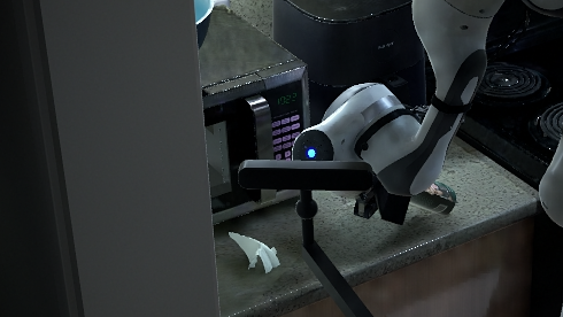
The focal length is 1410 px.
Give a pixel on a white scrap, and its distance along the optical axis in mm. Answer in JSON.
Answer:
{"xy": [254, 245], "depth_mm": 2393}

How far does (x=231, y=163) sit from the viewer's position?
244.6 cm

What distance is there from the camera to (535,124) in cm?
268.3

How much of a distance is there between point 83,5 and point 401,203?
0.847 m

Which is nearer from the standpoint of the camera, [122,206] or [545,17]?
[122,206]

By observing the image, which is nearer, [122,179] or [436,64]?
[122,179]

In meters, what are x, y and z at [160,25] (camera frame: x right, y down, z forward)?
(-0.127, -0.139, 1.475)

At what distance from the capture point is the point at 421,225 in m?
2.500

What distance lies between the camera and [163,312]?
64.76 inches

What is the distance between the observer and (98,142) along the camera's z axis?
1.499 meters

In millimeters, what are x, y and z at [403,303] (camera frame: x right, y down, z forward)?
(220, 261, 2532)

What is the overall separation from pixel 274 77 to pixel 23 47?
99.5 cm

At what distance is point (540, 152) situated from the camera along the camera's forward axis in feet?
8.524

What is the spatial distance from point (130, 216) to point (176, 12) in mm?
240

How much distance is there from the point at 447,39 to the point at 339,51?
0.716 metres

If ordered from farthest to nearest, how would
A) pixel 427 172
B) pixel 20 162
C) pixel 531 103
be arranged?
pixel 531 103, pixel 427 172, pixel 20 162

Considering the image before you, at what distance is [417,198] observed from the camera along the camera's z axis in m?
2.403

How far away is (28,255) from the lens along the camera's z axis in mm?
1745
